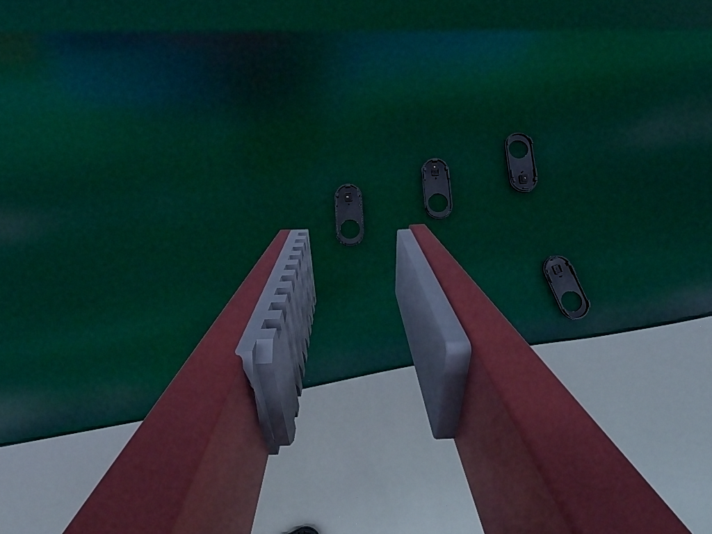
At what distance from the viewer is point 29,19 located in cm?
17.4

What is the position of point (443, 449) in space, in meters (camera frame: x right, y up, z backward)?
(0.039, -0.082, -0.136)

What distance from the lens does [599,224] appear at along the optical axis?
0.509 ft

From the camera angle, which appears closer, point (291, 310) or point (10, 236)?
point (291, 310)

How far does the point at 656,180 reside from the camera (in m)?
0.158

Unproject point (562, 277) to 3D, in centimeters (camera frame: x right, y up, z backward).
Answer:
(10.2, -0.5, -15.0)

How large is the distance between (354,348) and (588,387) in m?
0.109

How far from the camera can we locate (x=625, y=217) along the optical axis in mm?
156

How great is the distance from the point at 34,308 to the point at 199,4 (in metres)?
0.187

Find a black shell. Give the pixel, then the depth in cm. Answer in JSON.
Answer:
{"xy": [354, 213], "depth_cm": 15.5}

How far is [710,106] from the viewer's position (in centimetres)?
16.4

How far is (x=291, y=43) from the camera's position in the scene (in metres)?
0.171

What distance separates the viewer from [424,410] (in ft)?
0.454

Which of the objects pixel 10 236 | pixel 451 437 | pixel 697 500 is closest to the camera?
pixel 451 437

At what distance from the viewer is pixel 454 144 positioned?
162 mm

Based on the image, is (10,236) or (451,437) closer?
(451,437)

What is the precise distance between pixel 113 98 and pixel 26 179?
6.2 centimetres

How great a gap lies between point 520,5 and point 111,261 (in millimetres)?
263
